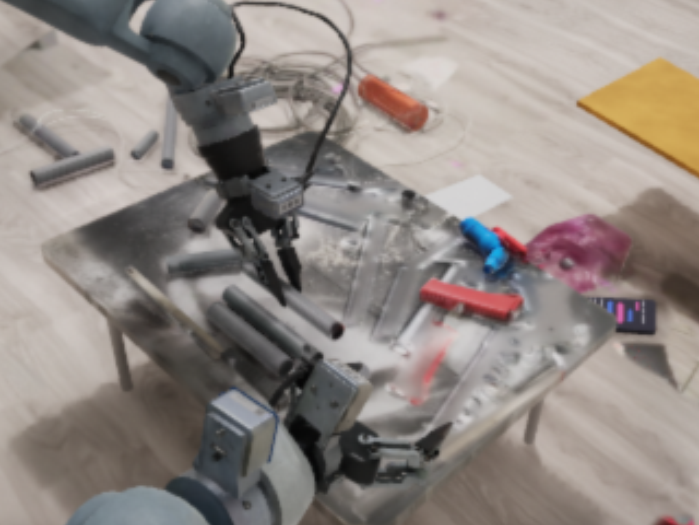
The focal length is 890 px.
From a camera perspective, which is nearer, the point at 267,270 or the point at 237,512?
the point at 237,512

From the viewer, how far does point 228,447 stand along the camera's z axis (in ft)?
1.91

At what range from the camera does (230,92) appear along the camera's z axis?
0.89m

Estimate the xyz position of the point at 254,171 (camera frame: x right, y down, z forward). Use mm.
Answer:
(-99, -96, 964)

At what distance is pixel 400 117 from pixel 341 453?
1.23 metres

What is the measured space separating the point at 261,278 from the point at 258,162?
5.11 inches

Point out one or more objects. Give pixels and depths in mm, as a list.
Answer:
- gray pipe [234,324]: 1009 mm

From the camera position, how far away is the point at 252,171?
0.96 m

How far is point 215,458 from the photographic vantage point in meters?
0.58

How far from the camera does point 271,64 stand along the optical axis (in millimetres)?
2015

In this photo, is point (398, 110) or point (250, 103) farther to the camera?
point (398, 110)

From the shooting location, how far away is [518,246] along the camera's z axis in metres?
1.13

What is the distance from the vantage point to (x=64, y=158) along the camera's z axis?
1.71 m

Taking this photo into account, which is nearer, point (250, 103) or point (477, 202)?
point (250, 103)

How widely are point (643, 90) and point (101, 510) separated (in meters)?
1.23

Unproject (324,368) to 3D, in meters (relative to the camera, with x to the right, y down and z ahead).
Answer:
(-0.018, 0.078, 0.660)

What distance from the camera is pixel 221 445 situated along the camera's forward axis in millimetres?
585

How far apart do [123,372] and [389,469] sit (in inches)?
25.52
